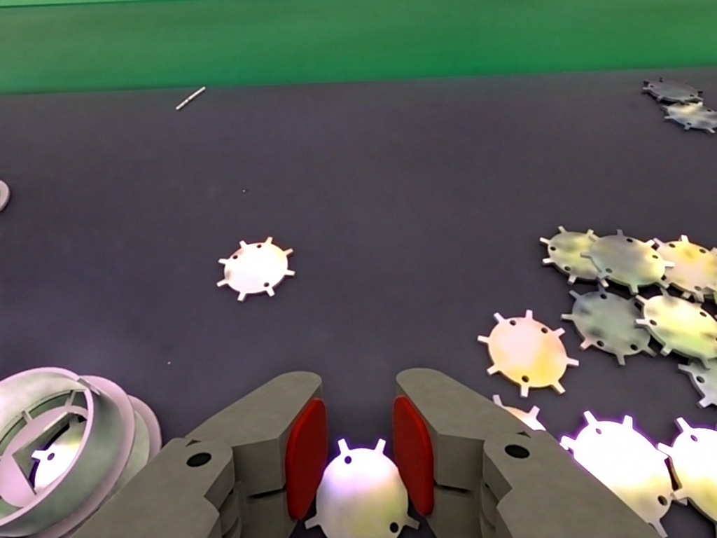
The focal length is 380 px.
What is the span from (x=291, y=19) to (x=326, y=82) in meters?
0.152

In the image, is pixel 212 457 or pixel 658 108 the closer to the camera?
pixel 212 457

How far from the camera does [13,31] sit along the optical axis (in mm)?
434

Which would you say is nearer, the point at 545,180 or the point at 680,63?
the point at 545,180

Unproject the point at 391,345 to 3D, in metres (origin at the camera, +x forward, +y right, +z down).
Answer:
(0.186, 0.016, 0.037)

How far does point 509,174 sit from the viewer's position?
10.15 inches

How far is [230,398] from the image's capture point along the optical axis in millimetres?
172

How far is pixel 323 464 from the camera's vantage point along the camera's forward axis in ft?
0.450

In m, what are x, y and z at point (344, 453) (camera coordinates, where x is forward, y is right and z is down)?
(0.155, -0.005, 0.074)

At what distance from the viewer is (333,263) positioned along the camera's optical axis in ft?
0.711

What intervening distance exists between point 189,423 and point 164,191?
161 millimetres

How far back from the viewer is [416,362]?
0.180 m

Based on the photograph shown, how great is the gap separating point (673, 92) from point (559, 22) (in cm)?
15.9

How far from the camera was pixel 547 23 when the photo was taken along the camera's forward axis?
1.317 ft

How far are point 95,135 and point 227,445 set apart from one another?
303 millimetres

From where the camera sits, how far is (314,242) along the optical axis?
227 millimetres

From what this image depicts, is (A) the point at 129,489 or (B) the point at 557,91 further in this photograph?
(B) the point at 557,91

